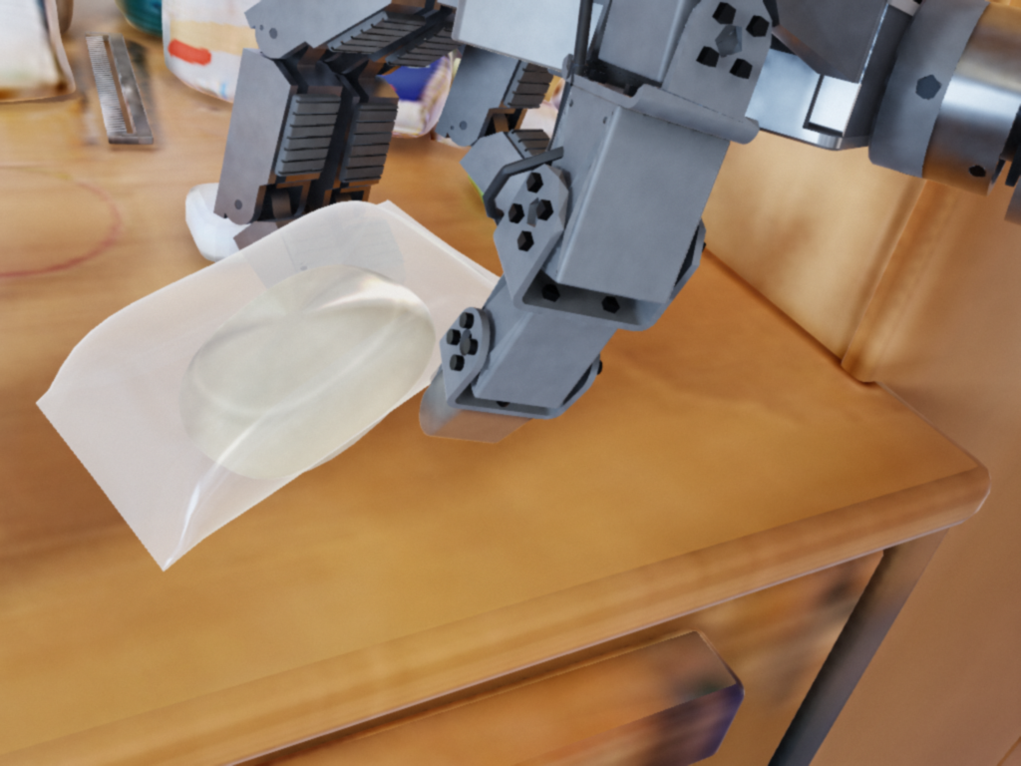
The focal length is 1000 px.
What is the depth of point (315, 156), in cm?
30.8
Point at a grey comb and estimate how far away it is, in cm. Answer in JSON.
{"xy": [134, 108], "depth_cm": 48.4}
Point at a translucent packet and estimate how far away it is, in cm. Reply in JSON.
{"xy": [307, 318], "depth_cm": 24.9}
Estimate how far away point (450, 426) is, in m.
0.255
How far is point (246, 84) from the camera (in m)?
0.293
